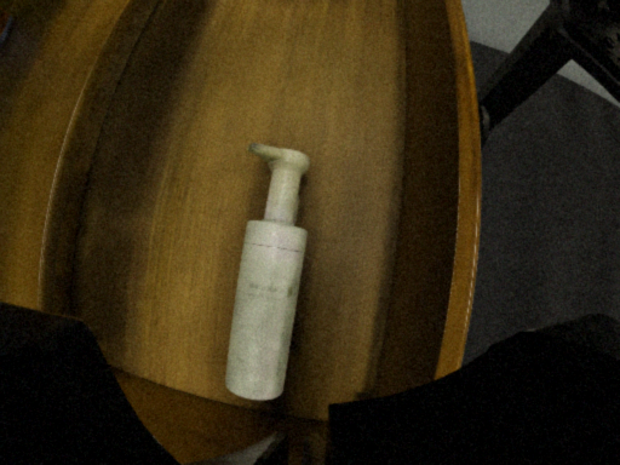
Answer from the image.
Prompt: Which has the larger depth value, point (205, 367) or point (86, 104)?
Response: point (205, 367)

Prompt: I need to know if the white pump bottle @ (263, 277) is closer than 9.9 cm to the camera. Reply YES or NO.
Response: NO

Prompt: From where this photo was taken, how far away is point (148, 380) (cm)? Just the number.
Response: 23.3

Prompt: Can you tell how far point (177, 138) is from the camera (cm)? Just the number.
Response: 25.8

